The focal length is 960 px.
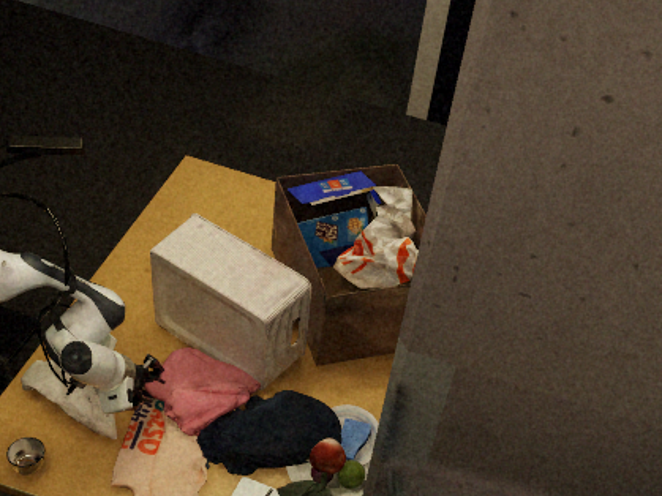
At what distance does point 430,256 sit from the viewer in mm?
1354

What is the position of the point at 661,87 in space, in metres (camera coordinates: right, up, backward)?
(0.379, 0.184, -1.083)

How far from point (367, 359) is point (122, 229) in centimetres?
167.3

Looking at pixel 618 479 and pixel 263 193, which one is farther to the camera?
pixel 263 193

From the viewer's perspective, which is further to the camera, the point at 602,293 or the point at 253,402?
the point at 253,402

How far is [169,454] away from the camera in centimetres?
222.7

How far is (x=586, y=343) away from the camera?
1.363m

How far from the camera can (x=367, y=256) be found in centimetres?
260.7

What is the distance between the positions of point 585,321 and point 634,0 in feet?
1.586

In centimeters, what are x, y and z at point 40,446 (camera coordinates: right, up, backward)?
(-64.9, -44.5, -219.0)

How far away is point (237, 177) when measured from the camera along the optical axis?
3031 millimetres

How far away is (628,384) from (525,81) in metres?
0.517

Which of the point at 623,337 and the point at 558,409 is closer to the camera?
the point at 623,337

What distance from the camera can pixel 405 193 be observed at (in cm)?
261.0

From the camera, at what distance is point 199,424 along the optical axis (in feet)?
7.453

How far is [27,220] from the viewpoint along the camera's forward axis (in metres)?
3.863

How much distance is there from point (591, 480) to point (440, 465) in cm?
26.0
